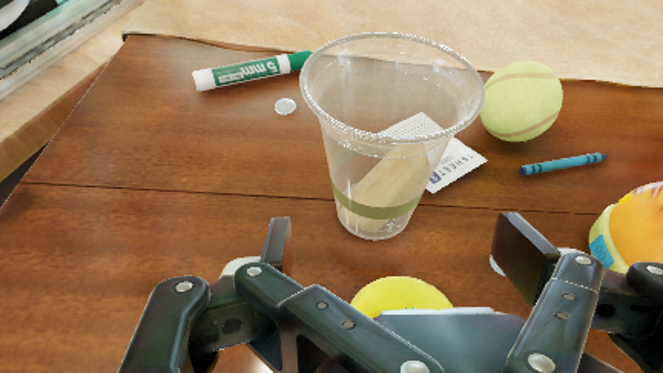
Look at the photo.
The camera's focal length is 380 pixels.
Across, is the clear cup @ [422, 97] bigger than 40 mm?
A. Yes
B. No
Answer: A.
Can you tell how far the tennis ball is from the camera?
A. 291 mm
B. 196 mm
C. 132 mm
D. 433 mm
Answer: A.
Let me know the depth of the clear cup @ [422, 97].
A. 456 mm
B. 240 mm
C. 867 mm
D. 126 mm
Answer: B.
